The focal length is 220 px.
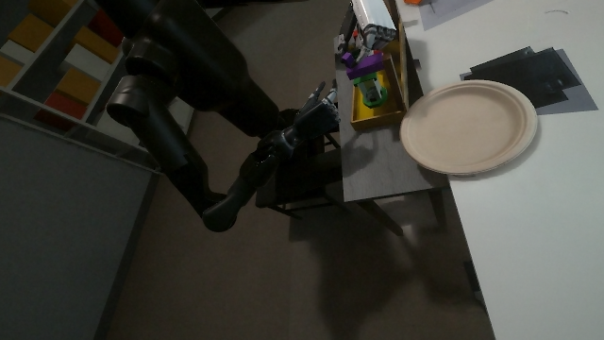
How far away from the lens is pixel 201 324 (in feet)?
5.14

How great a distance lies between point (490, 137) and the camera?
16.81 inches

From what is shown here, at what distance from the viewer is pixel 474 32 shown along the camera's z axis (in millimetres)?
531

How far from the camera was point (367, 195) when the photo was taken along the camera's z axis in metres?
0.58

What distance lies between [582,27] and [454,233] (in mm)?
822

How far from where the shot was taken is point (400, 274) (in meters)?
1.05

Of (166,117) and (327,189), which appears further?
(327,189)

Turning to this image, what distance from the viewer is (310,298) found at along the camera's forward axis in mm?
1231

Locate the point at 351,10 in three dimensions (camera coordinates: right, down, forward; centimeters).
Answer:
(10.0, -32.1, 44.9)

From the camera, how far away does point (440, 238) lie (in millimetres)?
1025

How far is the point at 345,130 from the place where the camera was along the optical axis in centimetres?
69.5

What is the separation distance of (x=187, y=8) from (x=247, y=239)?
144.0 cm

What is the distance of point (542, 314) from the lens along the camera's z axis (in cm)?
31.2

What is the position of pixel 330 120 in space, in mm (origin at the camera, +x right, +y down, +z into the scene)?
(69, -119, 533)

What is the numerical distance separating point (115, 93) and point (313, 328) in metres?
1.29

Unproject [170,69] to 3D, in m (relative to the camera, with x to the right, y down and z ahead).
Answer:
(-0.304, -0.232, 0.513)

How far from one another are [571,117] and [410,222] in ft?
2.70

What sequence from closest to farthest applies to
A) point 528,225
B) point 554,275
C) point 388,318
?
point 554,275 → point 528,225 → point 388,318

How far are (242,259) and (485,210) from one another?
5.042ft

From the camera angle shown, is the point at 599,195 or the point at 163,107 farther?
the point at 163,107

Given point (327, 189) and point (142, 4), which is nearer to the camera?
point (142, 4)

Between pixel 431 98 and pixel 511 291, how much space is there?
387mm

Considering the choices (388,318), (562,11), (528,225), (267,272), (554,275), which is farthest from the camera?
(267,272)
